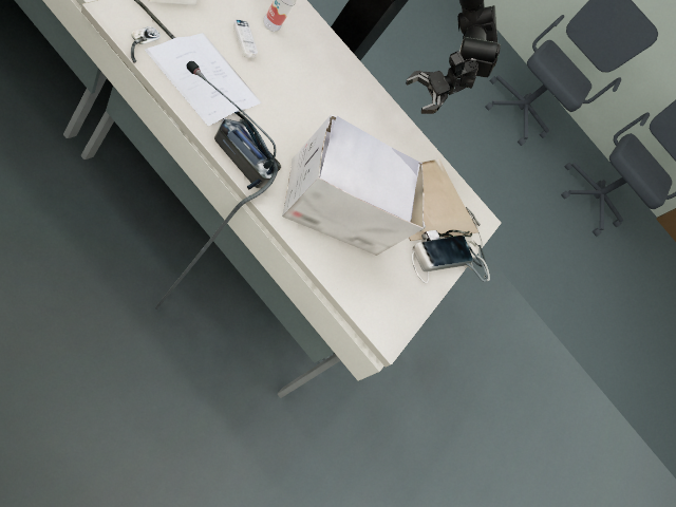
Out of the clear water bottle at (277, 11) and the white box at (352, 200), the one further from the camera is the clear water bottle.
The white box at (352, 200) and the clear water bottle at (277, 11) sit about 2.6 feet from each other.
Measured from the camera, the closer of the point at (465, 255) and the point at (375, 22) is the point at (465, 255).
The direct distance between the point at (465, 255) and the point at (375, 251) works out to 1.2 feet.
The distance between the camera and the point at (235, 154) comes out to 4.7 feet.
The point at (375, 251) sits 5.2 feet from the camera.
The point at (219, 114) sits 4.9 feet from the camera.
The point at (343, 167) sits 4.6 feet from the camera.
